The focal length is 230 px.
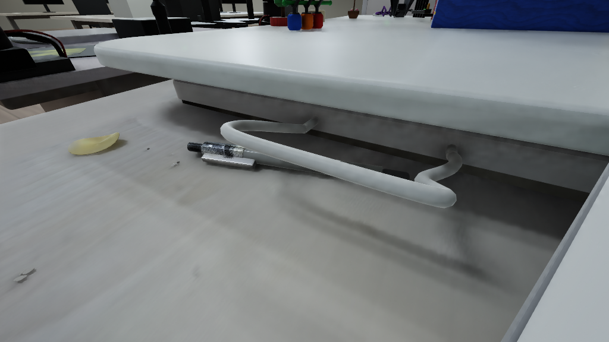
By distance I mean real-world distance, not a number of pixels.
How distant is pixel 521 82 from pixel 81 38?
0.85 m

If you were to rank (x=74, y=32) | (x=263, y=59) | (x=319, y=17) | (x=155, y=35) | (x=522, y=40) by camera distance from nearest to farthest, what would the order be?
1. (x=263, y=59)
2. (x=522, y=40)
3. (x=155, y=35)
4. (x=319, y=17)
5. (x=74, y=32)

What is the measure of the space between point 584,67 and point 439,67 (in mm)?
68

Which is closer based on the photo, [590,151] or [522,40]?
[590,151]

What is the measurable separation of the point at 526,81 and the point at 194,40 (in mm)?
225

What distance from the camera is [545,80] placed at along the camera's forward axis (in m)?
0.09

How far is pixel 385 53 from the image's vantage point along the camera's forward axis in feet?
0.46

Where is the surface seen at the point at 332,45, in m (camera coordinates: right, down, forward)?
(0.020, -0.093, 0.169)

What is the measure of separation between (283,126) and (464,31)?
0.26m

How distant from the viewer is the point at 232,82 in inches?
4.72

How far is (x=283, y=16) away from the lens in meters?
0.32

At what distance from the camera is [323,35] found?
22.1 cm

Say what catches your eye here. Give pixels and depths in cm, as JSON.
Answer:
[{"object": "blue barrel-shaped ornament", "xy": [291, 25], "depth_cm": 25.8}, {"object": "pale yellow curved slab", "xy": [79, 148], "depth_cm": 15.8}, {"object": "red barrel-shaped ornament", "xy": [319, 24], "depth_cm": 27.8}]

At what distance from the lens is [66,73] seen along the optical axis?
0.32 metres

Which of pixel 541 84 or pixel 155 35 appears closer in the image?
pixel 541 84

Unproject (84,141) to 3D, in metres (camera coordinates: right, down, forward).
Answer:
(-0.158, -0.022, 0.164)

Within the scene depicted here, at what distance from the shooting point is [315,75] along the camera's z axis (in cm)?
9.9

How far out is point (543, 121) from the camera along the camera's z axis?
0.07 m
